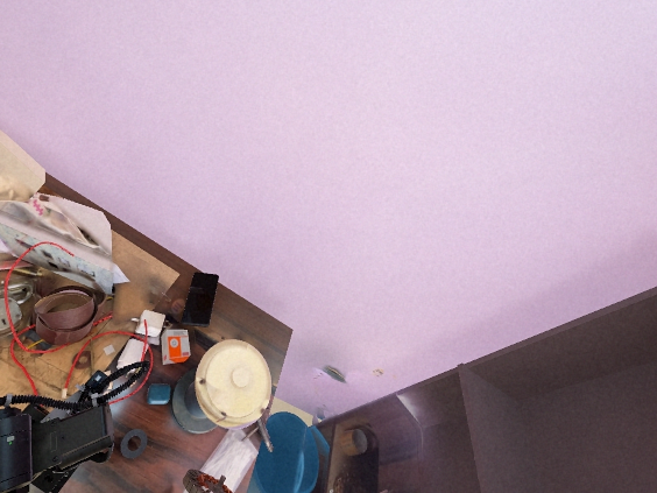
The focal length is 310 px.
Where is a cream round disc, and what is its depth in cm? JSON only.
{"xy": [232, 377], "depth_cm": 65.7}
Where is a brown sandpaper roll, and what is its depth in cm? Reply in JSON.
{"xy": [68, 322], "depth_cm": 67.2}
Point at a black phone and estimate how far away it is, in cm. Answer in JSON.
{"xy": [205, 291], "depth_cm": 93.9}
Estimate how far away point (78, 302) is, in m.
0.770
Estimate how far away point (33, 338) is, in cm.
69.4
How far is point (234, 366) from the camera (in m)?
0.682
